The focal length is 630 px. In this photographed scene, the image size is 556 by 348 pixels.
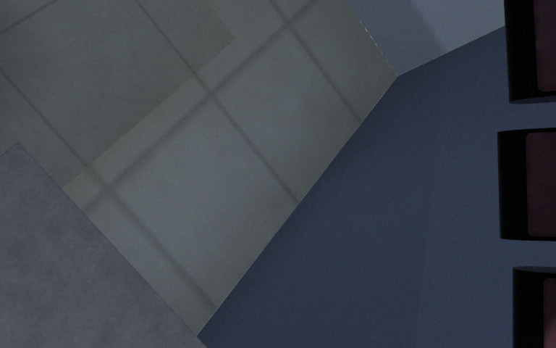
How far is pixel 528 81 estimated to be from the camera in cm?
14.2

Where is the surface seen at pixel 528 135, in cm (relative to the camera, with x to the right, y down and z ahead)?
(5.7, -0.9, 14.4)

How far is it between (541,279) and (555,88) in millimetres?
42

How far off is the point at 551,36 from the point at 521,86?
0.49 inches

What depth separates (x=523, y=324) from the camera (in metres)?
0.143

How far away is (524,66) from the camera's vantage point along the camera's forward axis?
143 mm

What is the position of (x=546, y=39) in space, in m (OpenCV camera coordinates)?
(0.059, -0.030, 0.138)

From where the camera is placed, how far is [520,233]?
0.480 feet

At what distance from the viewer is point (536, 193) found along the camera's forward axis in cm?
14.2

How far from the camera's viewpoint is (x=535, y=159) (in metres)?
0.142

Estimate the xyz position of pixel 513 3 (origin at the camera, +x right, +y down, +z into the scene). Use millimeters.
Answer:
(54, -39, 145)

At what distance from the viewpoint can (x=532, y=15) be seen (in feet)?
0.465

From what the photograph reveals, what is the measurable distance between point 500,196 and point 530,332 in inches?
1.26

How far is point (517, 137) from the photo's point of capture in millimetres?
147

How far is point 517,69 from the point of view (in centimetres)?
14.5

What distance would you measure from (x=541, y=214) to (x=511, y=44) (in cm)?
4.0
